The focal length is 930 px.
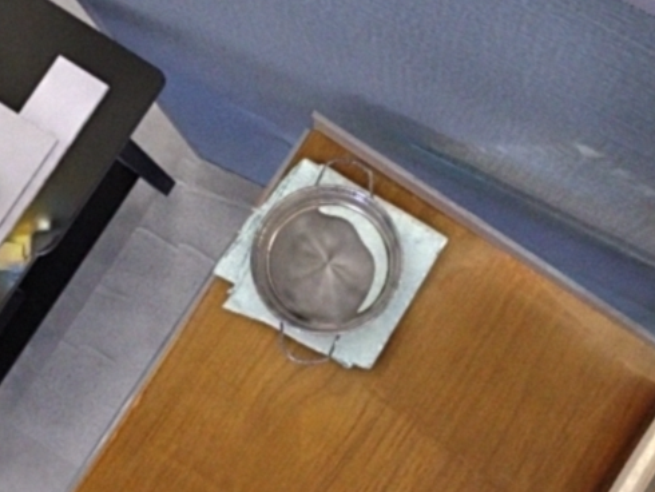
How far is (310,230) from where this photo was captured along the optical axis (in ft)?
2.072

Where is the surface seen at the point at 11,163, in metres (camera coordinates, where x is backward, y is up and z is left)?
(-0.646, 0.056, 0.214)

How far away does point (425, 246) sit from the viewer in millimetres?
628

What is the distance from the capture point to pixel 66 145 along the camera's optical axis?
65.2 cm

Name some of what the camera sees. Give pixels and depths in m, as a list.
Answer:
- silver pot (296, 243): 0.631 m

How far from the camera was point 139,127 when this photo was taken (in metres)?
1.345

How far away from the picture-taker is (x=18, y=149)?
647mm

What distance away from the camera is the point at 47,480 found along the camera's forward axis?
129.8cm

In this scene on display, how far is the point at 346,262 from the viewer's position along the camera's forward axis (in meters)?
0.629

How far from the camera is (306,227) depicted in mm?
632
